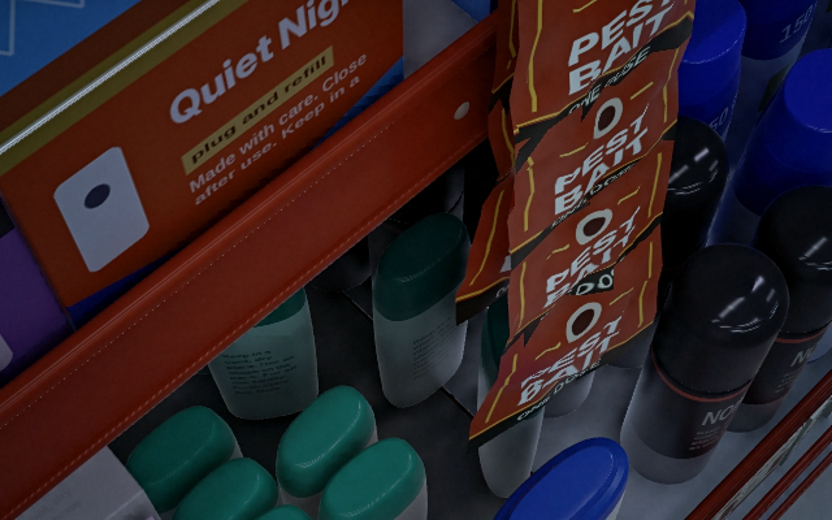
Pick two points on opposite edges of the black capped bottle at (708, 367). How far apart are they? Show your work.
Physical size ≈ 4.5 cm
Edges: (652, 339), (748, 387)
Apparent size = √((748 − 652)² + (387 − 339)²) = 107 px
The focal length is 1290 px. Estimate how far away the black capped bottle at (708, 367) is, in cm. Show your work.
Depth = focal length × physical size ÷ apparent size = 1290 × 4.5 ÷ 107 = 54.3 cm
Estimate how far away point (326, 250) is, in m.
0.371
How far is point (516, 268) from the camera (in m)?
0.400
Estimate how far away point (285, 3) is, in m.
0.286
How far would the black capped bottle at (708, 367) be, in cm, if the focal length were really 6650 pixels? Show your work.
Depth = focal length × physical size ÷ apparent size = 6650 × 4.5 ÷ 107 = 279.7 cm
